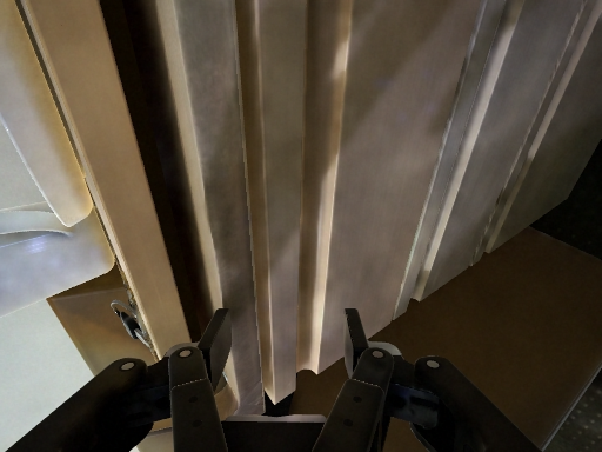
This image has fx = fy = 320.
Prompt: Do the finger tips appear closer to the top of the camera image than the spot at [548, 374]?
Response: yes

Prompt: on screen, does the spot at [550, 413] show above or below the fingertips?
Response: below

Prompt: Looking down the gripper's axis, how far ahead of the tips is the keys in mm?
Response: roughly 48 mm

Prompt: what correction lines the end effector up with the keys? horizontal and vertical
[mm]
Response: 111 mm to the left, 32 mm down

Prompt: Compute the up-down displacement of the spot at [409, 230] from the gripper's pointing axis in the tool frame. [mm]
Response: 30 mm up

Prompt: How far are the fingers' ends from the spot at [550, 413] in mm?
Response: roughly 343 mm

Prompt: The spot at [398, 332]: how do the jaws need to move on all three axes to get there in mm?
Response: 131 mm to the right, 133 mm down, 217 mm forward

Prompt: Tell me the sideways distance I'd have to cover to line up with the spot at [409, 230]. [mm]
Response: 91 mm to the right

